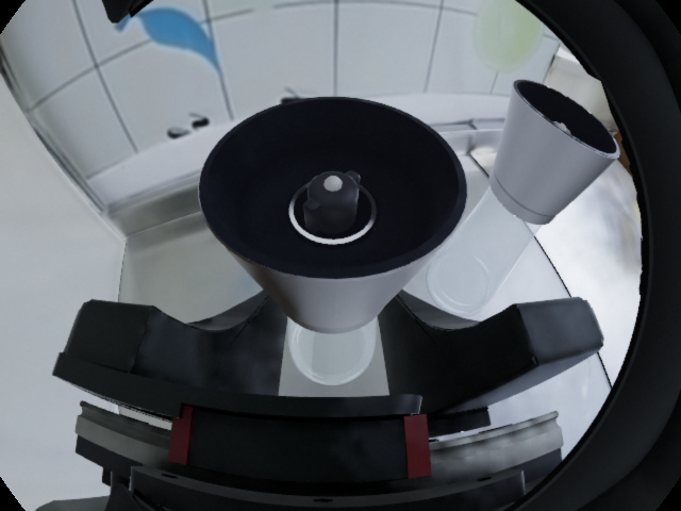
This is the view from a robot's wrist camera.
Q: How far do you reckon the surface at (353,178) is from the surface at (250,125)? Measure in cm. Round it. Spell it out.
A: Three centimetres
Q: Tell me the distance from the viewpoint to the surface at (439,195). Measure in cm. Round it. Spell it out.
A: Seven centimetres
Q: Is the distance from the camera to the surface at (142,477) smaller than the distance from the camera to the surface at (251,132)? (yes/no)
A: Yes
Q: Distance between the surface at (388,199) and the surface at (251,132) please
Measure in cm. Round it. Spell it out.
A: Four centimetres
